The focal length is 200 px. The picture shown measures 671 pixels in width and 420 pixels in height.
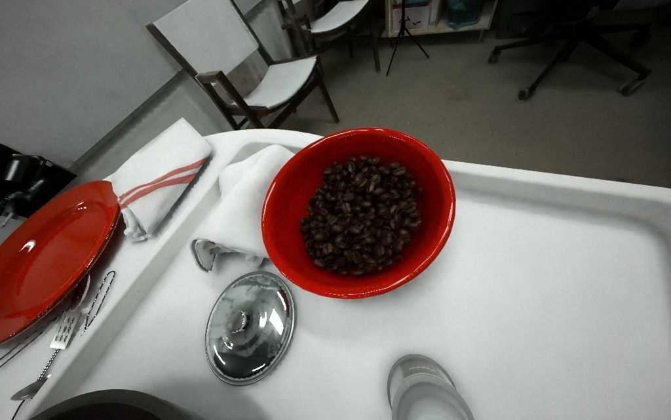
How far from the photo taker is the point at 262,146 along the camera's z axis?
300mm

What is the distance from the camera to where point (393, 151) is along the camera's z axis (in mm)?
202

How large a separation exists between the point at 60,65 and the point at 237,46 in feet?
2.42

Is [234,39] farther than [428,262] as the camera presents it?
Yes

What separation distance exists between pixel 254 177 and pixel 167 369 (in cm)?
20.2

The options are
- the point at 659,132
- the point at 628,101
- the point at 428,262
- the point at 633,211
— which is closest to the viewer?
the point at 428,262

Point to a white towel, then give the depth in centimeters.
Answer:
[138,189], 27.5 centimeters

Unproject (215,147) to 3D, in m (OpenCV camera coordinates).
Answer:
(-0.216, -0.112, 0.365)

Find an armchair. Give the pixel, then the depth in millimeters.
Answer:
(227, 38), 1127 millimeters

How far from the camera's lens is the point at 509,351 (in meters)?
0.14

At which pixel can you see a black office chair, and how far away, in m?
(529, 92), 1.093 m

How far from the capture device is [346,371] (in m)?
0.16

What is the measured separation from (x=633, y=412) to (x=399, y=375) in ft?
0.43

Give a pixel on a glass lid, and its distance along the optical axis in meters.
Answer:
[244, 335], 0.178 meters

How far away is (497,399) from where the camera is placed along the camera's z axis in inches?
5.15

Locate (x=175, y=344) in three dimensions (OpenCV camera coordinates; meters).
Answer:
(-0.160, 0.134, 0.203)

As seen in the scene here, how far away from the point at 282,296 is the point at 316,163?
140mm

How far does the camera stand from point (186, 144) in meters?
0.33

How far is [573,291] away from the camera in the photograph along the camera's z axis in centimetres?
14.7

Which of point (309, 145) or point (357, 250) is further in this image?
point (309, 145)

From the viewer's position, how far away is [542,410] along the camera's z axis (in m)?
0.12
